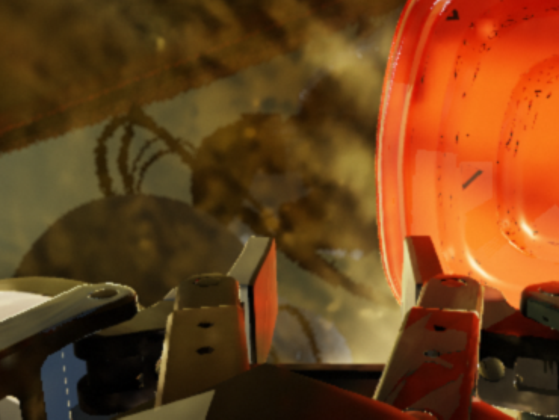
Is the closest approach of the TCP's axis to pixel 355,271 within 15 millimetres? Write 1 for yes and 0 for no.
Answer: 0
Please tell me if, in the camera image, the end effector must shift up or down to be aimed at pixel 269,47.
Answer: Up
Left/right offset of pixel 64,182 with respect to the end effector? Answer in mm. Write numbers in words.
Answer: Left by one hundred three millimetres
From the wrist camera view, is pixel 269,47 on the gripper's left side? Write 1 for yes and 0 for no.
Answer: 1
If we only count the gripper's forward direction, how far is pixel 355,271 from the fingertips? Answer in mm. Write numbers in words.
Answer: Seventy-four millimetres
